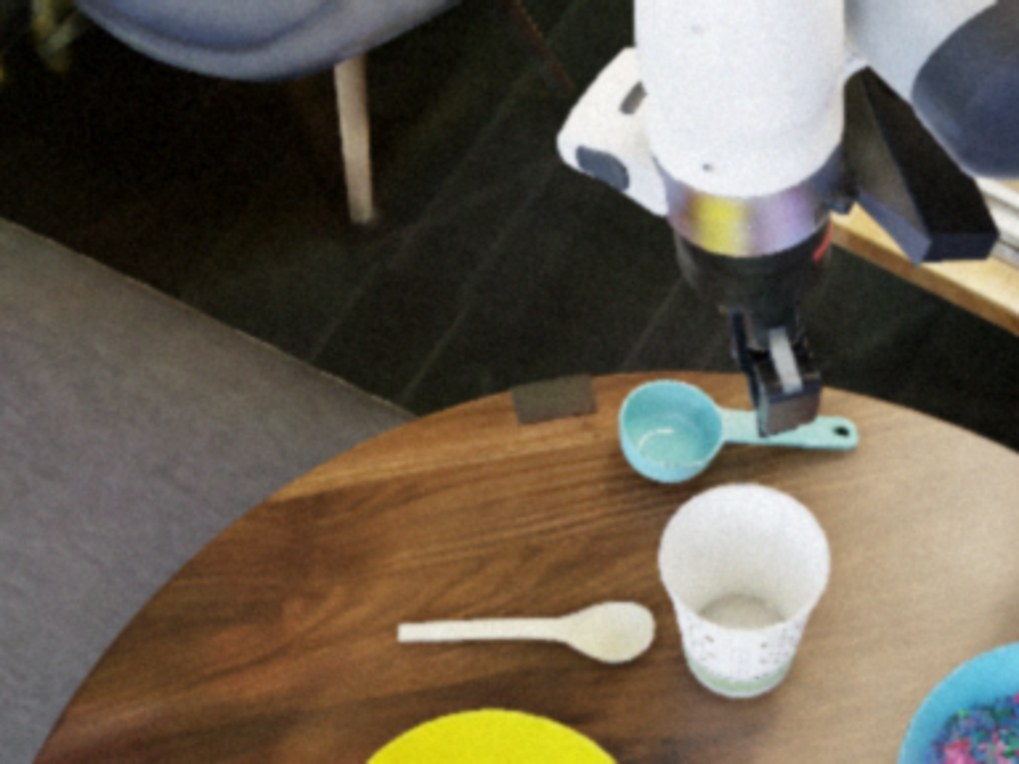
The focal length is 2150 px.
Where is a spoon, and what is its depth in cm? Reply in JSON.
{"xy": [609, 622], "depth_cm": 122.9}
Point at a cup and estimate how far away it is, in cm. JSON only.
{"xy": [747, 600], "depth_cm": 122.4}
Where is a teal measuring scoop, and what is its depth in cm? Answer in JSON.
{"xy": [691, 428], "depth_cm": 128.9}
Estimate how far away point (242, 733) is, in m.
1.215
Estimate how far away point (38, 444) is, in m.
2.115
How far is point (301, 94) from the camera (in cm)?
279.2
